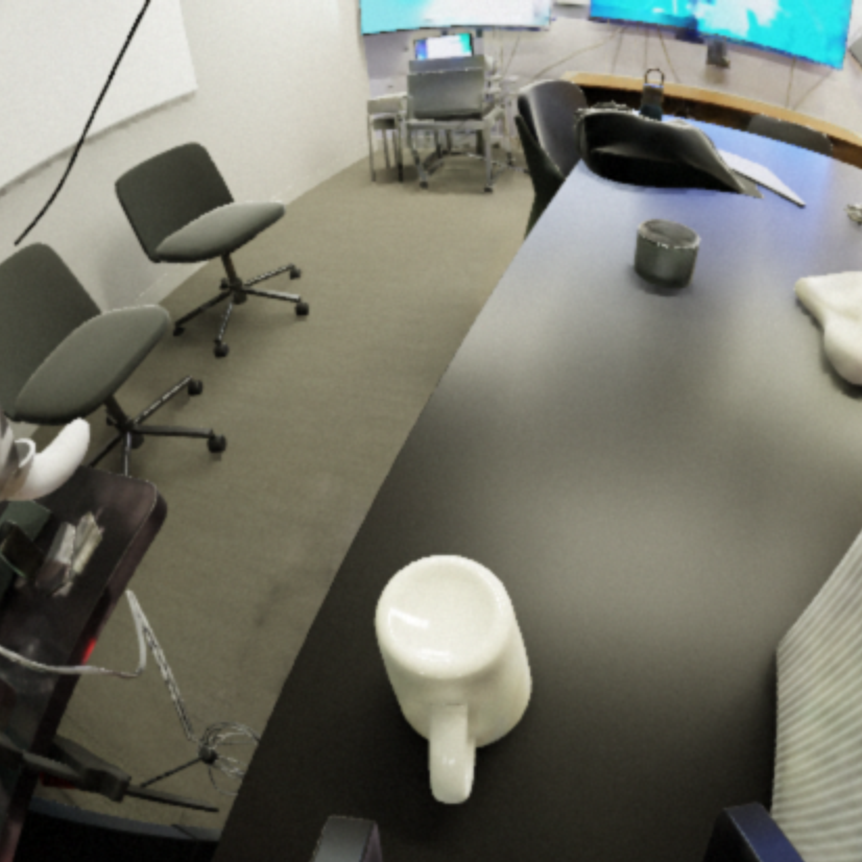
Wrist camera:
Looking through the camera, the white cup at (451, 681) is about 0.194 metres away.
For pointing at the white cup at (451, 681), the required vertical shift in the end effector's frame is down.
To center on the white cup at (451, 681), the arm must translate left.
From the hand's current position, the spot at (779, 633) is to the right.
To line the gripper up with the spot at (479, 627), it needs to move 0.013 metres to the left.
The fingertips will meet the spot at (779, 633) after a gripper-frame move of 0.187 metres to the right, 0.047 metres down and 0.228 metres forward.
